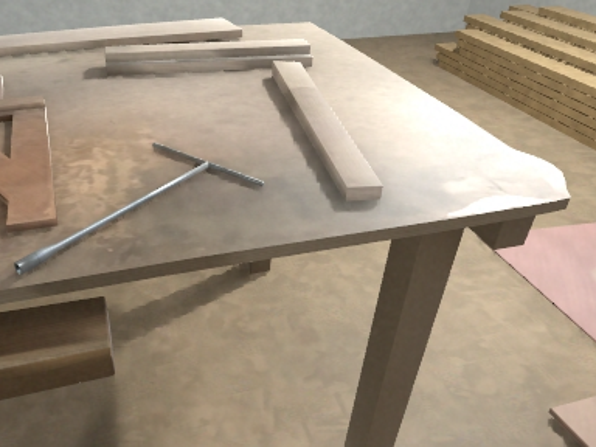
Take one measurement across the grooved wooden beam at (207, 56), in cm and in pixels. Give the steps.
True size ≈ 42.3 cm
Edge pixels: (105, 61), (310, 52)
Size in the image = sqrt((310 - 105)^2 + (61 - 52)^2) = 205 px
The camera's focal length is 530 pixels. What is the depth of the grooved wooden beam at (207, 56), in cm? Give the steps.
Distance = focal length * true size / size in the image = 530 * 42.3 / 205 = 109.4 cm
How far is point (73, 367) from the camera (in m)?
0.525
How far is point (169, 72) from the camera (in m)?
1.054
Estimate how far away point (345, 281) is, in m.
1.724
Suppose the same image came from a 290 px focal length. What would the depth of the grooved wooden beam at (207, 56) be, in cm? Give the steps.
Distance = focal length * true size / size in the image = 290 * 42.3 / 205 = 59.8 cm
